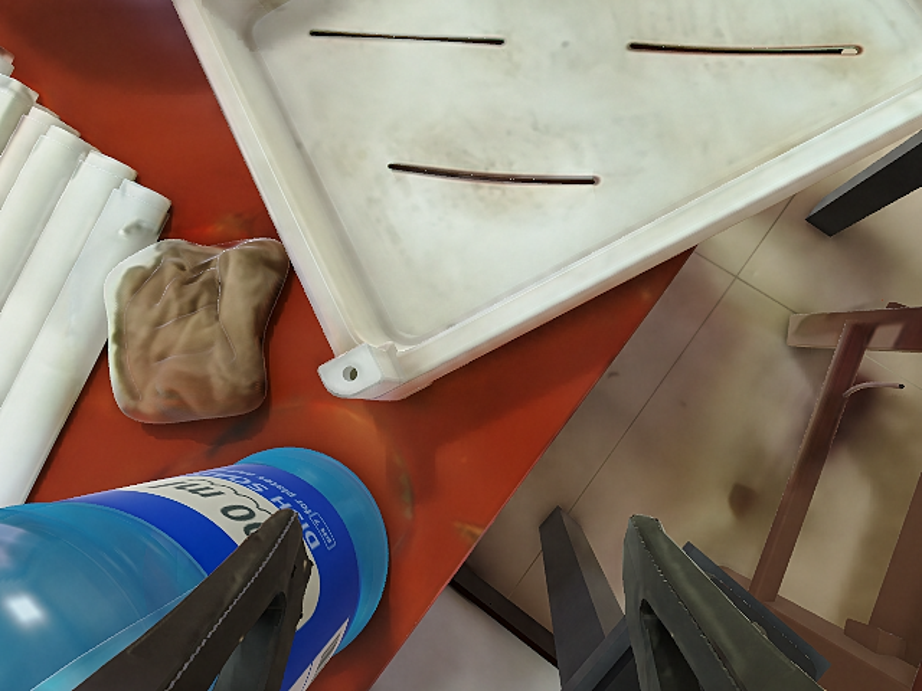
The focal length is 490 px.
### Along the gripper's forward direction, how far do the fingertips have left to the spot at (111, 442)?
16.4 cm.

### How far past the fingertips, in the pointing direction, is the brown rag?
16.9 cm.

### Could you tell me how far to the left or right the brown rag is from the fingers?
Left by 16.2 cm.

